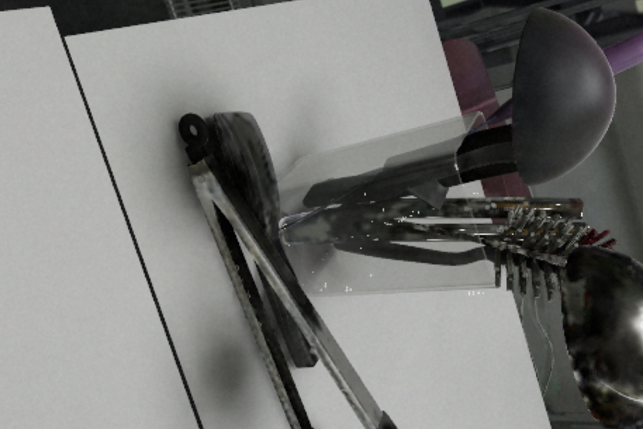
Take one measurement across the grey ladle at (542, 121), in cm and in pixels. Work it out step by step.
Real span ~ 7.5 cm
Opposite edges: (517, 170), (588, 33)
Span in pixels = sqrt((588 - 517)**2 + (170 - 33)**2) = 154 px
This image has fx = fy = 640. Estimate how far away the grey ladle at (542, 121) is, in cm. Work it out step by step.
Depth = focal length * real span / span in pixels = 640 * 7.5 / 154 = 31.2 cm
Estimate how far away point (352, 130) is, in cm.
67.8
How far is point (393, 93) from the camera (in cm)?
79.8
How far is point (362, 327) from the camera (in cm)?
60.8
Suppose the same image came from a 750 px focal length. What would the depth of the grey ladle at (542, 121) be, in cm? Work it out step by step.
Depth = focal length * real span / span in pixels = 750 * 7.5 / 154 = 36.5 cm
